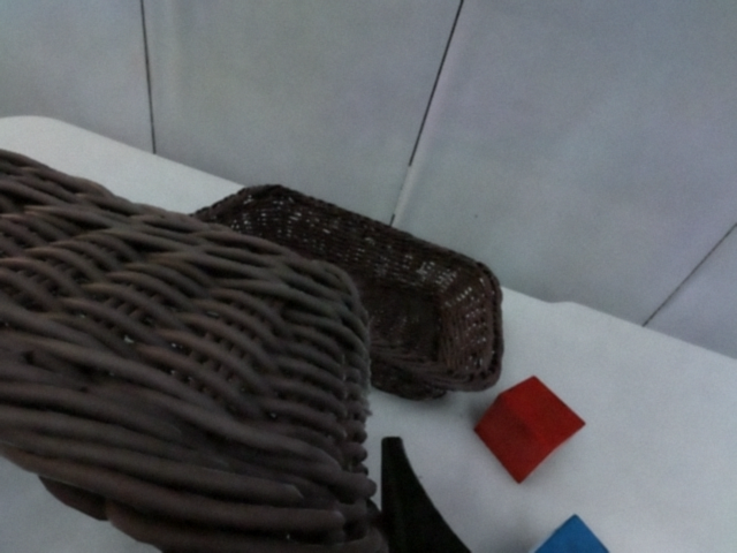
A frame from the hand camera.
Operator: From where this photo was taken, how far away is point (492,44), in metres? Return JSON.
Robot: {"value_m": 0.408}
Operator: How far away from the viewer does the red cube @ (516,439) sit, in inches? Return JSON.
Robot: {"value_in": 10.4}
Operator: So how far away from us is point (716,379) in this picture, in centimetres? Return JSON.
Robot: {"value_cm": 45.7}
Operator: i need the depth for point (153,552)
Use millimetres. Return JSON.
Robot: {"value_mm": 186}
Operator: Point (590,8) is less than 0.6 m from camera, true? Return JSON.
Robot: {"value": true}
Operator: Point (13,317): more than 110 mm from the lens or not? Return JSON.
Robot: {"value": false}
